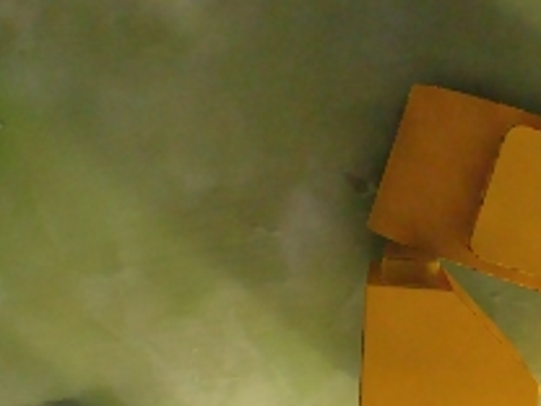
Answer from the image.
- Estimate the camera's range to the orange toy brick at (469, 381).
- Approx. 13.9 cm
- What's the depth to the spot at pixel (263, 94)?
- Approx. 17.4 cm
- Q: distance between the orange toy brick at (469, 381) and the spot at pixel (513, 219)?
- Approx. 3.1 cm
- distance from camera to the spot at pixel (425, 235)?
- Approx. 15.2 cm
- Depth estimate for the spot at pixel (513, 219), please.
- Approx. 14.3 cm
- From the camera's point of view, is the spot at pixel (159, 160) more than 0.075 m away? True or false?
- True
